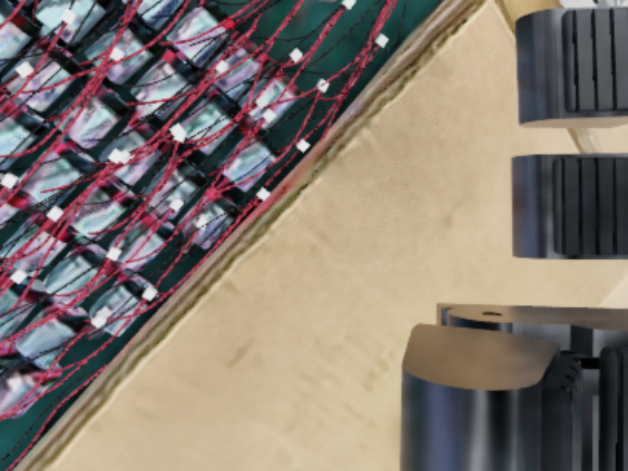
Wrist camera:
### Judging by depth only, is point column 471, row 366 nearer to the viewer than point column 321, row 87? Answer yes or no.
yes

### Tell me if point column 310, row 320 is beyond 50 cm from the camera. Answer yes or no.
no

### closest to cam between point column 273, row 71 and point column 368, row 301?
point column 273, row 71

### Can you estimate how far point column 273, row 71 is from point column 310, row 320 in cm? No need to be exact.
around 11 cm

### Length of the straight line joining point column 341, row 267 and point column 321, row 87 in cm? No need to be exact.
around 8 cm

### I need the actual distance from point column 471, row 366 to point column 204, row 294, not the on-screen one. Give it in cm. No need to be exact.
around 17 cm

